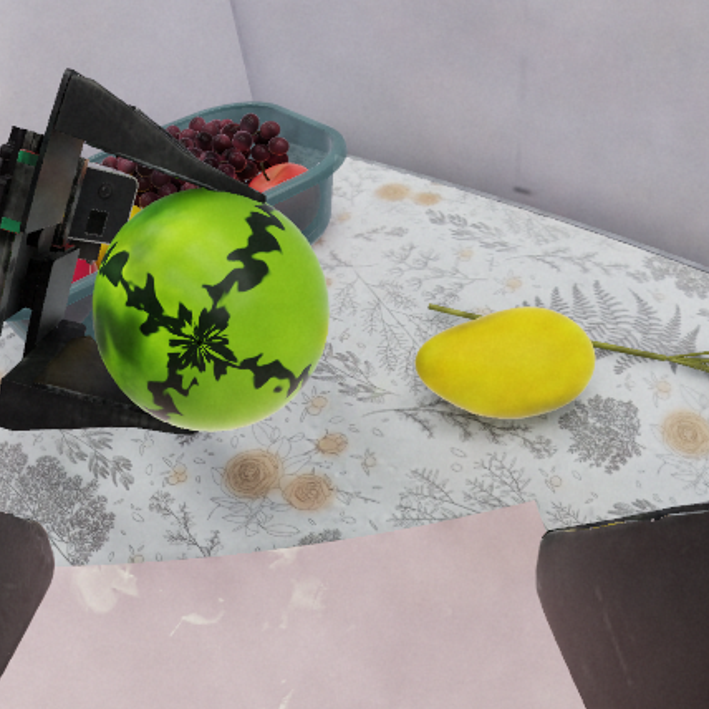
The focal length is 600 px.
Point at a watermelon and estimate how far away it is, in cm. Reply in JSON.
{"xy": [212, 355], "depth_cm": 17.3}
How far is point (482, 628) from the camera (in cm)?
26.9
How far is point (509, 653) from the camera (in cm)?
25.5
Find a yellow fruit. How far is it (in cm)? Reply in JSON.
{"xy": [472, 368], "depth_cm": 33.8}
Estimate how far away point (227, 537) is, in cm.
34.0
